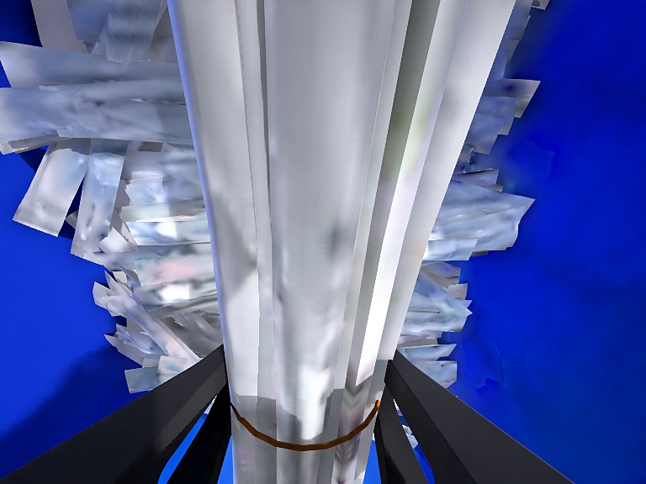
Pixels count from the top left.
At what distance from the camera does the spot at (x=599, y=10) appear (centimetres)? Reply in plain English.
The spot at (x=599, y=10) sits 13.5 centimetres from the camera.
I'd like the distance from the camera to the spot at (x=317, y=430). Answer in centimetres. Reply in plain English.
From the lens, the spot at (x=317, y=430) is about 7.0 centimetres away.
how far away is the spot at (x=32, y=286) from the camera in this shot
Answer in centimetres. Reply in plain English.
Looking through the camera, the spot at (x=32, y=286) is about 17.0 centimetres away.
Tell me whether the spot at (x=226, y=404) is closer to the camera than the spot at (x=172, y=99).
yes
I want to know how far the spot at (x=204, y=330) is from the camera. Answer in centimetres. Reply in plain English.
Judging by eye, the spot at (x=204, y=330) is 21.9 centimetres from the camera.
